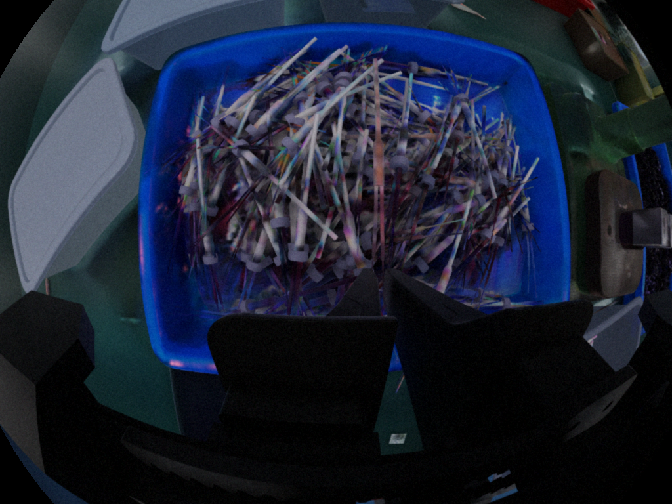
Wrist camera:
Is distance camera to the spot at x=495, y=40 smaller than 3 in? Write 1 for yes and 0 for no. 0
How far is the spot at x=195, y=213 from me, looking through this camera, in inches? 5.4
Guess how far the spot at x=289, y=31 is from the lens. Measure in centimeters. 12.2
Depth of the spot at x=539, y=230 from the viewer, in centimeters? 14.9
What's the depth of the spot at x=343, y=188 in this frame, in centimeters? 12.3
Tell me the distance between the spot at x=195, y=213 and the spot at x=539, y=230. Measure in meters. 0.231
